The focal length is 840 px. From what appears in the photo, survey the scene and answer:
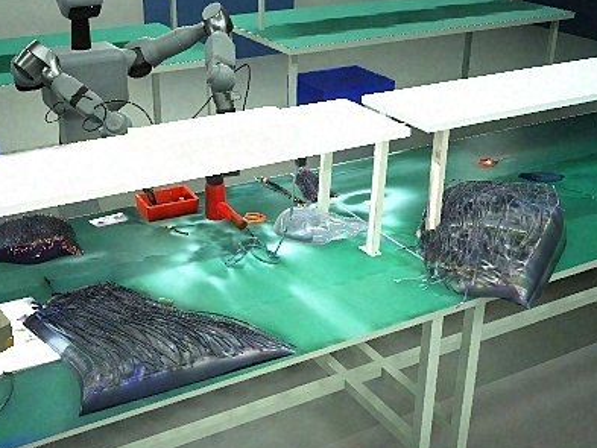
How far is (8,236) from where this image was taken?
251.8 cm

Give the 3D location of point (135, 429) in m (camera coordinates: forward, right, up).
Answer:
(2.937, -0.578, -0.730)

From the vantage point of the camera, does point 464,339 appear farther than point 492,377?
No

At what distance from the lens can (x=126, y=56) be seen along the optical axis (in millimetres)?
3136

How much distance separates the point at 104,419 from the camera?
1853 mm

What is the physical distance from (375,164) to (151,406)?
989mm

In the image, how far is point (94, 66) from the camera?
3.036 metres

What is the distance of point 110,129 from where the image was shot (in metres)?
2.587

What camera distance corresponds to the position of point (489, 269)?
7.826ft

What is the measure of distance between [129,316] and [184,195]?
2.786 feet

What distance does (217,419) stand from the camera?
2.703 meters

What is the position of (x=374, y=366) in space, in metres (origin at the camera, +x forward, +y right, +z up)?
(2.998, 0.273, -0.514)

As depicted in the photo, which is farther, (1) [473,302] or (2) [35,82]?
(2) [35,82]

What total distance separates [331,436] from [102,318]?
3.709 feet

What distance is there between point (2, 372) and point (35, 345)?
0.129 meters

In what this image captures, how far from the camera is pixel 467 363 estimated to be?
101.04 inches

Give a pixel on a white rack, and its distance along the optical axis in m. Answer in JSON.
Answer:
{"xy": [380, 166], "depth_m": 2.445}

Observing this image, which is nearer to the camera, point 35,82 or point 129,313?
point 129,313
